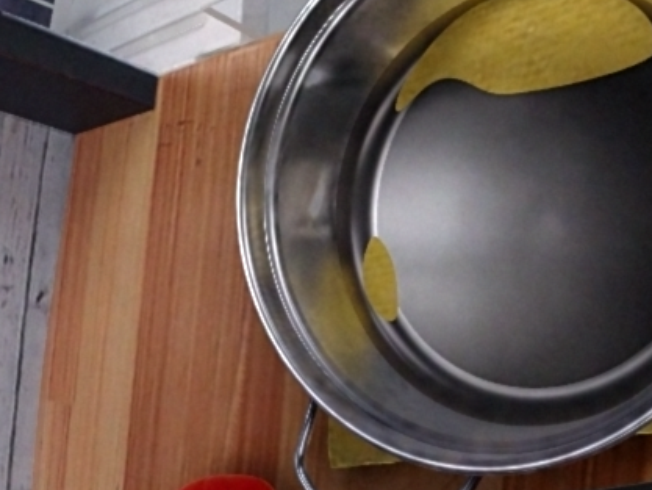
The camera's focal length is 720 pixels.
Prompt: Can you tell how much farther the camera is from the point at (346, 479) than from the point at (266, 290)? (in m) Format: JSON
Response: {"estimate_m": 0.025}

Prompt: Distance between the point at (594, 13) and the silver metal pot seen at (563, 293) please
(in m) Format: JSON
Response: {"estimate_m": 0.054}

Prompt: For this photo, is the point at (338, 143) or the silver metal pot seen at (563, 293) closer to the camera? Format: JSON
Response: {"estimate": "silver metal pot seen at (563, 293)"}

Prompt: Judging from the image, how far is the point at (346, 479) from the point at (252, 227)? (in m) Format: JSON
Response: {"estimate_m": 0.064}

